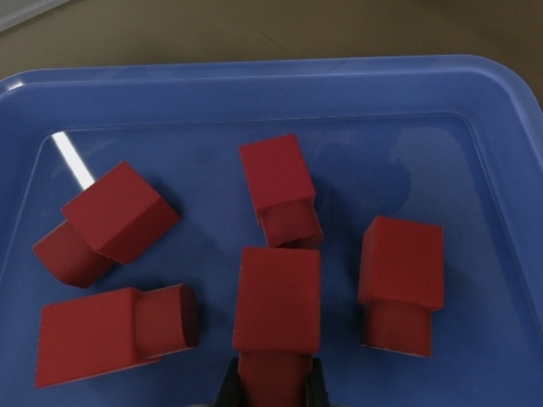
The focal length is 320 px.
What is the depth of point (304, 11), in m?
0.265
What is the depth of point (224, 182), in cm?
19.7
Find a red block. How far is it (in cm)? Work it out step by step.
Position in the image: (282, 369)
Endpoints: (234, 326), (320, 330)
Span in pixels = √((320 - 234)² + (330 - 326)²) = 86 px
Physical span ≈ 3.1 cm
Depth = focal length · physical span / span in pixels = 320 · 3.1 / 86 = 11.5 cm
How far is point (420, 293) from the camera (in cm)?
13.8
